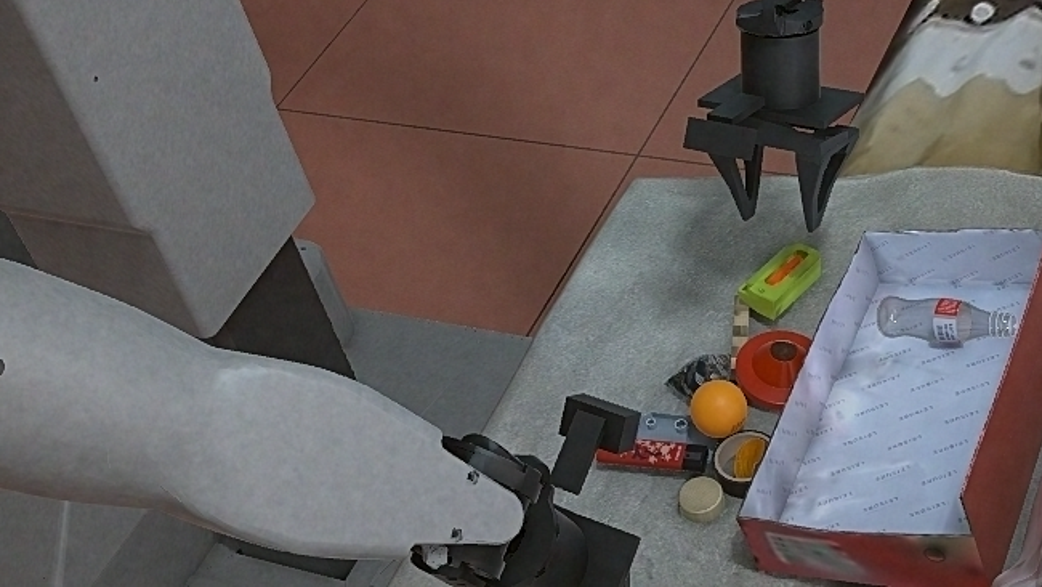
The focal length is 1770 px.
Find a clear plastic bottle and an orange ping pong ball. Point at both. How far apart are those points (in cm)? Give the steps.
Clear plastic bottle: at (943, 329), depth ≈ 127.8 cm
Orange ping pong ball: at (723, 404), depth ≈ 125.9 cm
Offset across the image ≈ 16.8 cm
Depth offset = 127.8 − 125.9 = 1.9 cm
Distance = √(offset across the image² + depth offset²) = √(16.8² + 1.9²) = 16.9 cm
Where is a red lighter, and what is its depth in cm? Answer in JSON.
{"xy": [654, 457], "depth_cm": 127.0}
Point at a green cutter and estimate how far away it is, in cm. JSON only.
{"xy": [779, 278], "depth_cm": 137.4}
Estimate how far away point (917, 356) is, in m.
1.296
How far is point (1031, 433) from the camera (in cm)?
117.1
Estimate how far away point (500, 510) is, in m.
0.924
